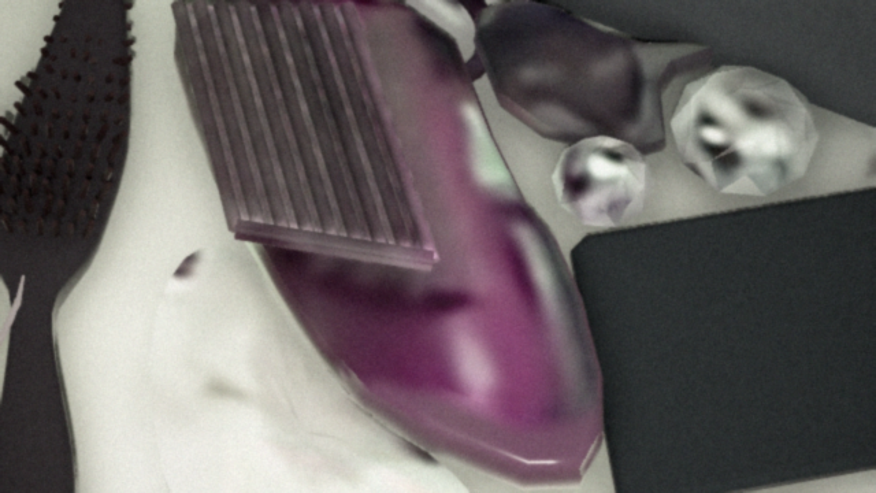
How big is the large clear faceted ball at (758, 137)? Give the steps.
Actual size ≈ 4.0 cm
Edges: (677, 105), (810, 158)
Apparent size = √((810 - 677)² + (158 - 105)²) = 143 px
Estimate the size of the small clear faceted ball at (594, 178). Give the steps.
Actual size ≈ 2.7 cm
Edges: (557, 163), (648, 200)
Apparent size = √((648 - 557)² + (200 - 163)²) = 98 px
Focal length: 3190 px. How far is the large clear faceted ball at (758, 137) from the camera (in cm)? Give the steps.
Depth = focal length · actual size / apparent size = 3190 · 4.0 / 143 = 89.2 cm
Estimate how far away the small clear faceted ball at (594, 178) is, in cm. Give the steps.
Depth = focal length · actual size / apparent size = 3190 · 2.7 / 98 = 87.9 cm
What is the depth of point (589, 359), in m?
0.85
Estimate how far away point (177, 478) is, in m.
0.84
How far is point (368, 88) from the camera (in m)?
0.87
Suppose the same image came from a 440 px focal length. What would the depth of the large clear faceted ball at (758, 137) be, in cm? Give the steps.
Depth = focal length · actual size / apparent size = 440 · 4.0 / 143 = 12.3 cm
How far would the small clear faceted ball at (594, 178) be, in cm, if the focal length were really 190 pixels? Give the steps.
Depth = focal length · actual size / apparent size = 190 · 2.7 / 98 = 5.2 cm
